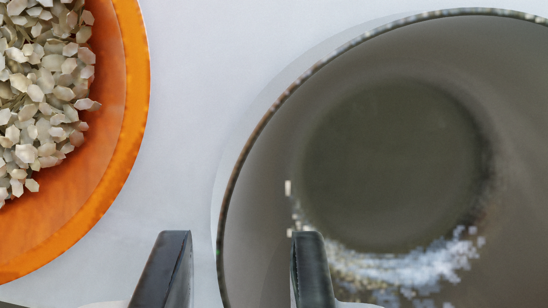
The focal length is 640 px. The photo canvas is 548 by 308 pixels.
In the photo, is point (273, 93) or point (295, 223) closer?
point (273, 93)

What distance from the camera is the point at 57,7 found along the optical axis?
0.548 feet

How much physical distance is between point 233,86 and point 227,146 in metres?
0.044

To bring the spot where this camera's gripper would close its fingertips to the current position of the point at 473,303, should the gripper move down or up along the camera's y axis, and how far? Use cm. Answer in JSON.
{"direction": "down", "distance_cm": 2.3}

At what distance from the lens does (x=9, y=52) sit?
0.543ft

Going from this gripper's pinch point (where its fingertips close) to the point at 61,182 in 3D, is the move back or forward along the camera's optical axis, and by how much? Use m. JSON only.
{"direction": "forward", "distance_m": 0.036}

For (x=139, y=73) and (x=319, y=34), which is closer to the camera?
(x=139, y=73)

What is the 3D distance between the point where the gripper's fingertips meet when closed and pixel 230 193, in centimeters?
1.7

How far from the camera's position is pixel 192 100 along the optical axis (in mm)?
203

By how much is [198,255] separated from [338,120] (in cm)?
6.5

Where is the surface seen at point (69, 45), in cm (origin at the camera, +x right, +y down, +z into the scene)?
(-5.4, -2.9, 16.9)

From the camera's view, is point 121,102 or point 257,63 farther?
point 257,63

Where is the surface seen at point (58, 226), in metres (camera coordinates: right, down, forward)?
(-0.055, 0.019, 0.165)

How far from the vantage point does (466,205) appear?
22.0 cm

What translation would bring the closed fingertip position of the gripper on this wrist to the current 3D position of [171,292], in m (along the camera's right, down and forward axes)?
(-0.011, -0.001, -0.029)

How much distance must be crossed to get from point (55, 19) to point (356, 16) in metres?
0.089

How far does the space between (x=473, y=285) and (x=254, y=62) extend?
10.3 centimetres

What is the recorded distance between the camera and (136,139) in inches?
6.23

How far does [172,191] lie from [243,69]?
4.7 cm

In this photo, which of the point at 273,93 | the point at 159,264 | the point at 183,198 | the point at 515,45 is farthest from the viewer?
the point at 183,198

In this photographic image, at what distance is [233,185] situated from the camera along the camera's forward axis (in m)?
0.147

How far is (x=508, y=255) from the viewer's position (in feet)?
0.690

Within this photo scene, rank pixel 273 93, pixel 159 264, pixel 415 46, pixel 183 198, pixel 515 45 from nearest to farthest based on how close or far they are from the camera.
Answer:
pixel 159 264, pixel 273 93, pixel 515 45, pixel 415 46, pixel 183 198

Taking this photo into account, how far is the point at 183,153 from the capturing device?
0.682 ft

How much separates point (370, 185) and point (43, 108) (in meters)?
0.106

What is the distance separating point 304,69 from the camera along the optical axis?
0.143 meters

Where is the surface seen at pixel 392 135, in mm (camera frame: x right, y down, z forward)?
(39, -6, 211)
